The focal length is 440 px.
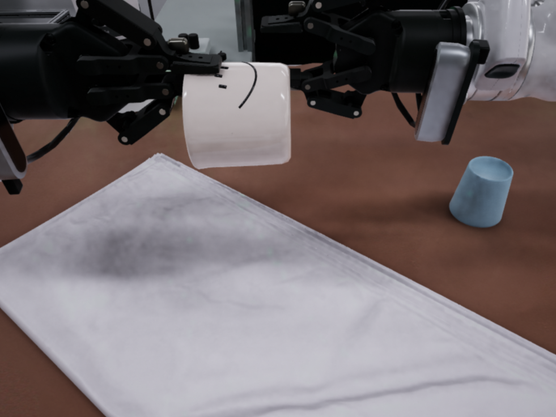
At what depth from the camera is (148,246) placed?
0.616 m

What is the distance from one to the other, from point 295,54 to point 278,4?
0.513ft

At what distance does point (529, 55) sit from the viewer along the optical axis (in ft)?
1.256

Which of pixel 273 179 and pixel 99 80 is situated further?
pixel 273 179

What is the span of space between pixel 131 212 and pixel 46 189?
7.04 inches

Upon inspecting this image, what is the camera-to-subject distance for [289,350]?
0.493 m

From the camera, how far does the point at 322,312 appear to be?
53.3 centimetres

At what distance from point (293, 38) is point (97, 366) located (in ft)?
3.771

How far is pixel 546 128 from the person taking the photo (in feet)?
2.754

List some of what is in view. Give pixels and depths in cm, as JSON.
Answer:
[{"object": "cup", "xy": [486, 177], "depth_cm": 61.2}, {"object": "white mug", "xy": [219, 128], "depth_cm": 34.7}]

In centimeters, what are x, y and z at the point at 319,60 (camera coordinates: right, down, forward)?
(13.3, -47.0, 141.2)

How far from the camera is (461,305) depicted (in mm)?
550

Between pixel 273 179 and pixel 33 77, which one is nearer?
pixel 33 77

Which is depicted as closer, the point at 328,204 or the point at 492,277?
the point at 492,277

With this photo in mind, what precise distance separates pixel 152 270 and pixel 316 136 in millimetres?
407

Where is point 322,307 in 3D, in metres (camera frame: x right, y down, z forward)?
(0.054, 0.120, 0.537)

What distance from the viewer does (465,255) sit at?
2.000 feet

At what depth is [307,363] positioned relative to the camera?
0.481 m
